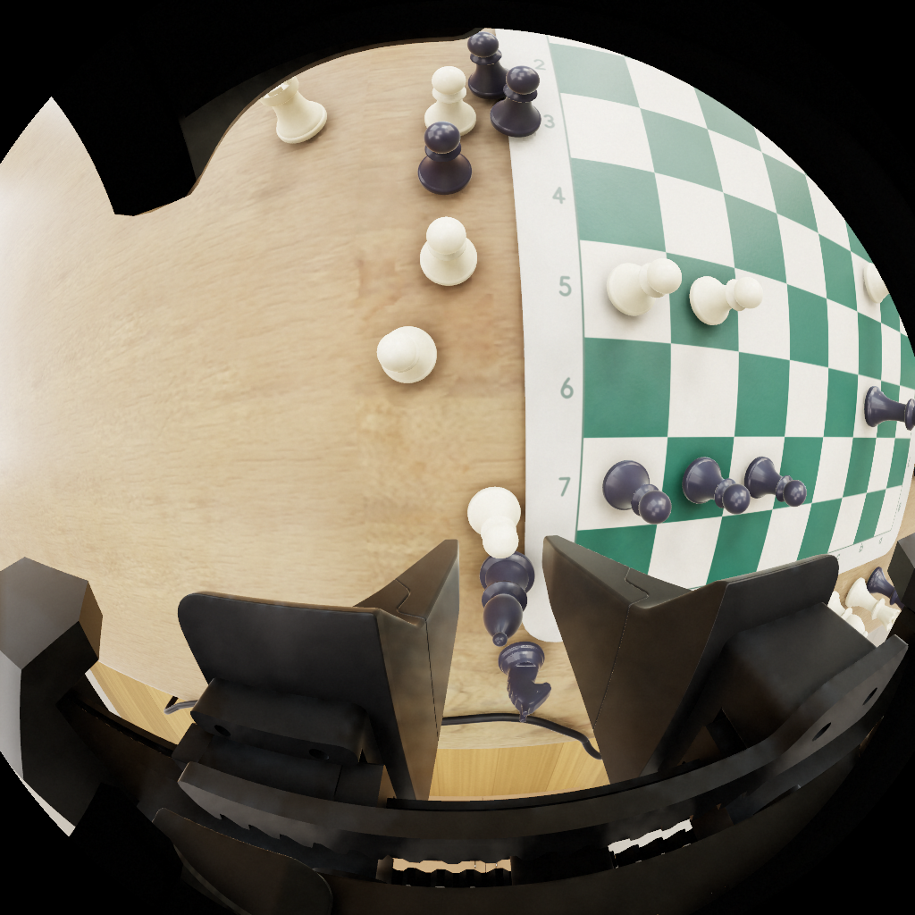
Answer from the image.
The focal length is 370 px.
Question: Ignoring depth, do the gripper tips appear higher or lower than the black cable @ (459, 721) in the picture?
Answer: Higher

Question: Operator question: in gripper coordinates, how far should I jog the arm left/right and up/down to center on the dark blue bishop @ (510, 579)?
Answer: 0.7 cm right, 2.3 cm down

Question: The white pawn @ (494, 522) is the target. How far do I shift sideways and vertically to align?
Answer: 0.1 cm left, 0.4 cm up

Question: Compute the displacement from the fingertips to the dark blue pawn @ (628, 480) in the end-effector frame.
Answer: 5.0 cm right, 1.6 cm up, 2.4 cm forward

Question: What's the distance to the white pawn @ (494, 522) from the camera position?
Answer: 12.4 cm

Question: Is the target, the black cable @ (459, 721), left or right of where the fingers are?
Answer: Left

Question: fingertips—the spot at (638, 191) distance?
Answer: 15.0 cm

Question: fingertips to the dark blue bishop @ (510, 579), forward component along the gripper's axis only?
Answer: 2.2 cm

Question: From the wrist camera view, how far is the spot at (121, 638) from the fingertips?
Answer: 29.4 cm

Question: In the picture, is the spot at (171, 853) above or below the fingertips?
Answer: Below

